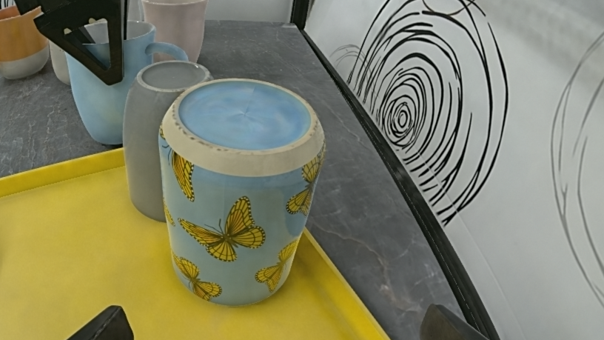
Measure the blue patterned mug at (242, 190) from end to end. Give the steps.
True size ≈ 13.5 cm
Edge pixels: (242, 78), (242, 305)
Size in the image = 305 - 78 = 227 px
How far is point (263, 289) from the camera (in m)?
0.21
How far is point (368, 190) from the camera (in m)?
0.32
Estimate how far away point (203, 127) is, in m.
0.16
